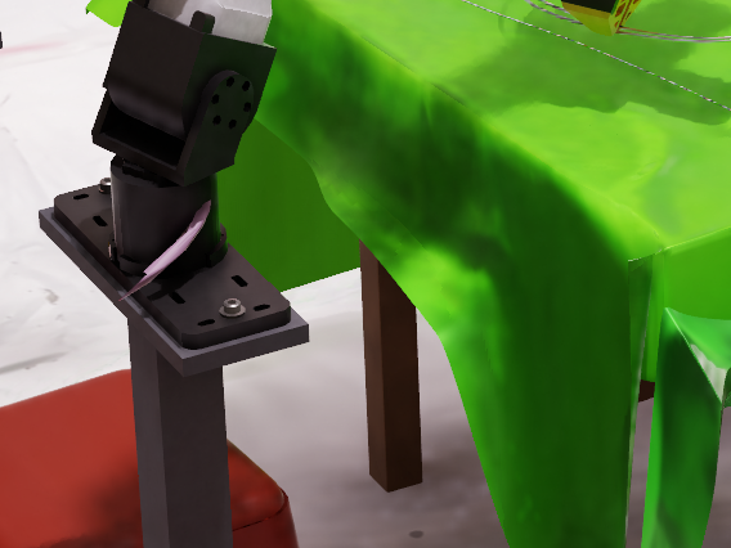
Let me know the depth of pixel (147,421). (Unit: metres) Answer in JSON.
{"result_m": 2.46}
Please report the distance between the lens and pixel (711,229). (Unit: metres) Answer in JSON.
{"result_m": 2.47}
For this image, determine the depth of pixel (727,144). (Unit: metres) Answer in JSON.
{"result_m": 2.57}
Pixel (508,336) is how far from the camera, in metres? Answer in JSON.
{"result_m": 2.59}
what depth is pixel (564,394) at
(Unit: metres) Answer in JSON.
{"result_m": 2.56}
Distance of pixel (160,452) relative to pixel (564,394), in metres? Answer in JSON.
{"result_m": 0.27}
